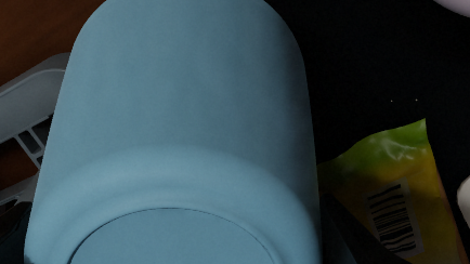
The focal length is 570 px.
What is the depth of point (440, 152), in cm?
22.8
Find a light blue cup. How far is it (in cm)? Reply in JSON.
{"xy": [159, 199], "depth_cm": 9.5}
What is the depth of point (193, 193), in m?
0.095
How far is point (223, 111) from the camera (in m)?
0.107
